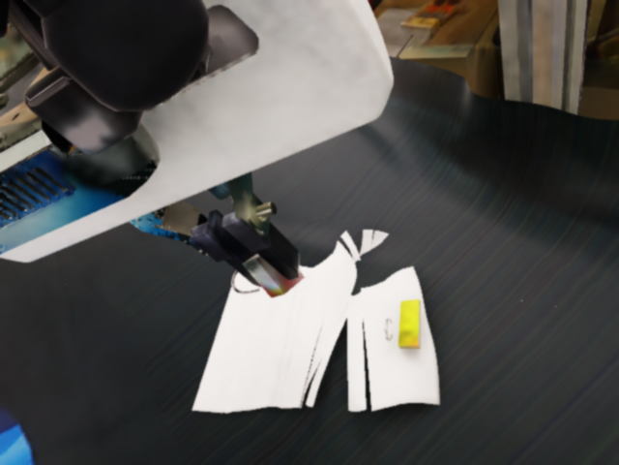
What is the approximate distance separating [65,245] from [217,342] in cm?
14.9

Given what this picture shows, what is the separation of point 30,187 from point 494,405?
22.5 cm

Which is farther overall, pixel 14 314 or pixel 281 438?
pixel 14 314

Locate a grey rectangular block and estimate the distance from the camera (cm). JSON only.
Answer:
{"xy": [272, 276], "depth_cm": 21.5}

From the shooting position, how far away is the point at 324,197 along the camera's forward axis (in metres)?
0.361

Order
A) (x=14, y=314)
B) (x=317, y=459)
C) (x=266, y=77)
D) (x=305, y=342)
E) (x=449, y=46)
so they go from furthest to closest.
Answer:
(x=449, y=46) → (x=14, y=314) → (x=305, y=342) → (x=317, y=459) → (x=266, y=77)

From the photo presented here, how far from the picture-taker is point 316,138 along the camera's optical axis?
135 millimetres

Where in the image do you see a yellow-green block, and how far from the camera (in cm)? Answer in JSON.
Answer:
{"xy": [408, 334], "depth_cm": 23.5}

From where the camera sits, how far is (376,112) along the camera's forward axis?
12.8 cm

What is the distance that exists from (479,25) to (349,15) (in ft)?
4.137

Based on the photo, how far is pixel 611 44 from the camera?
1083 mm

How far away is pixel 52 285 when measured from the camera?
444mm

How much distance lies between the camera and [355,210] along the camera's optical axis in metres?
0.336

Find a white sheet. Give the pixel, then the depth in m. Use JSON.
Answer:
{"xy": [251, 323], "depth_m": 0.301}

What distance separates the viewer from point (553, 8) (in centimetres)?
18.9

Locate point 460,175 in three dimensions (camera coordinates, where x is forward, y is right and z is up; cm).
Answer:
(30.6, 11.7, 4.4)

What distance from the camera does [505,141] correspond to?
0.272 metres

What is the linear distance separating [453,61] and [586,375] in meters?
1.081

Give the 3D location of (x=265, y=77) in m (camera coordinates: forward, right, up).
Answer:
(0.117, -0.013, 0.045)

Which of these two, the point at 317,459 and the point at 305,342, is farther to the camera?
the point at 305,342
